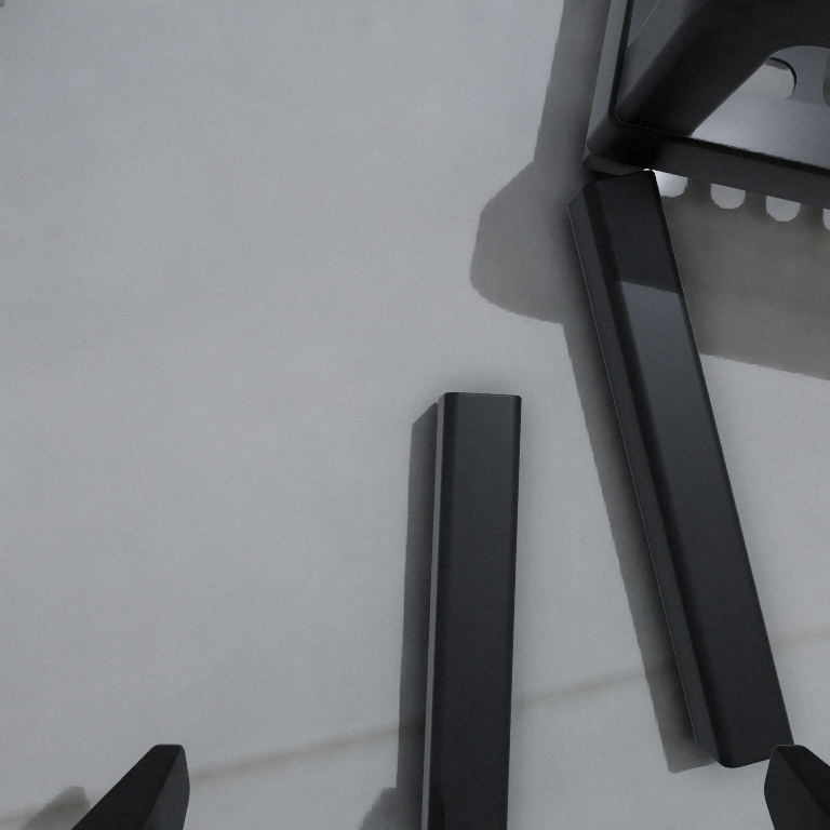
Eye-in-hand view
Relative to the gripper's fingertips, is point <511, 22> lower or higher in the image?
Higher.
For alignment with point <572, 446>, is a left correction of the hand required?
No.
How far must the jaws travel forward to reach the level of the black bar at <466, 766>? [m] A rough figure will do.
About 0.07 m.
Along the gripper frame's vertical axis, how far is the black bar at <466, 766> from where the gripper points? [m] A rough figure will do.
0.08 m down.
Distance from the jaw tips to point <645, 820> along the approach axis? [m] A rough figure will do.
About 0.08 m.
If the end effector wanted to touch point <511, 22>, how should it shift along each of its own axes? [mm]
21 mm to the right, then 114 mm up, then 190 mm forward.
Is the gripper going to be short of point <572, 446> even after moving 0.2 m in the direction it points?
No.
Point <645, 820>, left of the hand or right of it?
Right.
